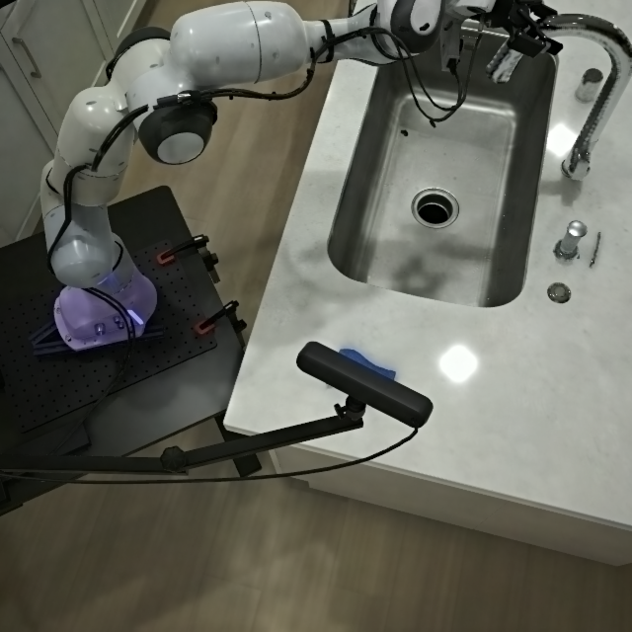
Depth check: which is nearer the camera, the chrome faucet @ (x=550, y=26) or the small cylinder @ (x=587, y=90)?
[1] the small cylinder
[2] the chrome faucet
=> 2
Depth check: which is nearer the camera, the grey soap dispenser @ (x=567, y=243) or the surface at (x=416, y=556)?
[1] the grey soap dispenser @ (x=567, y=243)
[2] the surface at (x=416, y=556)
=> 1
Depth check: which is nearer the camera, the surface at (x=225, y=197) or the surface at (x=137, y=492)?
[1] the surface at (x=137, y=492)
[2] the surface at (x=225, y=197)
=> 1
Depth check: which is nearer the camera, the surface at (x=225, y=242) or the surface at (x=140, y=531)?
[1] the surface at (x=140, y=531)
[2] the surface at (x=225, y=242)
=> 1
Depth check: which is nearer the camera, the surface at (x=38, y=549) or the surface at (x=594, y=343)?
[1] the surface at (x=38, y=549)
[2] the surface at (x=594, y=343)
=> 2
